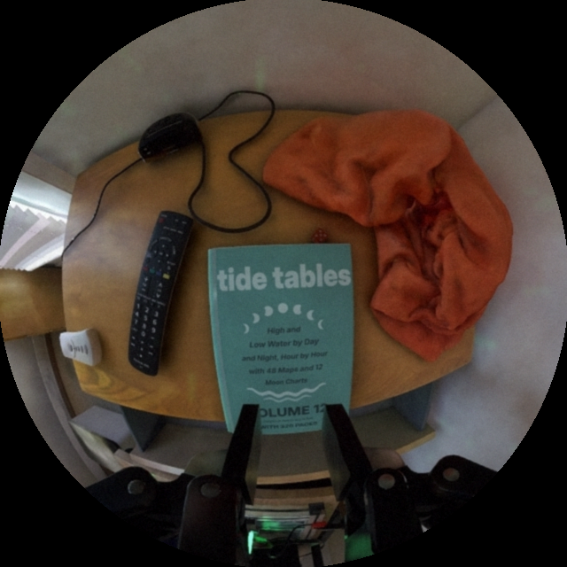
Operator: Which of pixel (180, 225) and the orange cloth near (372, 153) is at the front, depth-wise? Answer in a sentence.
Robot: Between the orange cloth near (372, 153) and pixel (180, 225), the nearer to the camera turns out to be the orange cloth near (372, 153).
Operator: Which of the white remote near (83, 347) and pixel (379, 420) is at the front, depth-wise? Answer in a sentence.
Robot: Between pixel (379, 420) and the white remote near (83, 347), the nearer to the camera turns out to be the white remote near (83, 347).
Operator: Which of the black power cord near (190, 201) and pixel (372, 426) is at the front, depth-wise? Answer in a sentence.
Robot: Between pixel (372, 426) and the black power cord near (190, 201), the nearer to the camera turns out to be the black power cord near (190, 201).
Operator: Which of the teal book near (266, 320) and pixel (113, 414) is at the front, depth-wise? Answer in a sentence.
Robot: Between pixel (113, 414) and the teal book near (266, 320), the nearer to the camera turns out to be the teal book near (266, 320).
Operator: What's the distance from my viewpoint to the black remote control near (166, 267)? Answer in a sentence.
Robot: The black remote control near (166, 267) is at a depth of 20.1 centimeters.
